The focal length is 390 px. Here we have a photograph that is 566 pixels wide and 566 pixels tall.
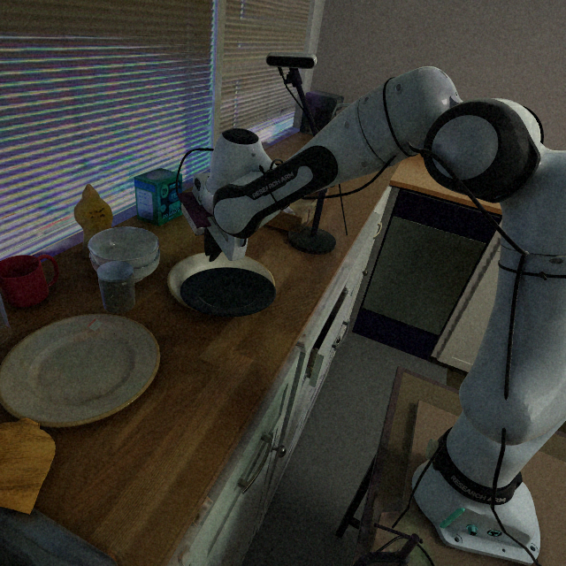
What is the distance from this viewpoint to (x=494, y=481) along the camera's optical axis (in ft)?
1.591

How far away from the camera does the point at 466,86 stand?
209.7 centimetres

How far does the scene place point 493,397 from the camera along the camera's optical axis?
0.464 meters

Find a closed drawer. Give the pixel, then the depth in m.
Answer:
(231, 476), 0.618 m

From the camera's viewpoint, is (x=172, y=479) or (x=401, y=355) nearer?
(x=172, y=479)

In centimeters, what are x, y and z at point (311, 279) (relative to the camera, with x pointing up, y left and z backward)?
(0.8, -7.8, -104.3)

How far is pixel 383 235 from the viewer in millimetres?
1994

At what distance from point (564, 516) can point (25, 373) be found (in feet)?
3.342

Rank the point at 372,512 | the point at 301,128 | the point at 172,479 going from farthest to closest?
the point at 301,128, the point at 372,512, the point at 172,479

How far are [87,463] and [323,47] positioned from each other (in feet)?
7.990

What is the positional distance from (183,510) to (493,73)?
2404mm

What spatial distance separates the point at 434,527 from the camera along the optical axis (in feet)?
2.259

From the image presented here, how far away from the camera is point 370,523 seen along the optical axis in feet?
2.298

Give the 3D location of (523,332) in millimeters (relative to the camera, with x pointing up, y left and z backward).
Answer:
(-61, -293, -471)

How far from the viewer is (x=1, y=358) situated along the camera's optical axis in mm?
694

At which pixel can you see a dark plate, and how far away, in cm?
[259,291], 91.8 cm

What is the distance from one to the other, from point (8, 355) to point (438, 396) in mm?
927

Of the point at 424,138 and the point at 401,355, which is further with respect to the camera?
the point at 401,355

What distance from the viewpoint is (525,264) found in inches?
18.04
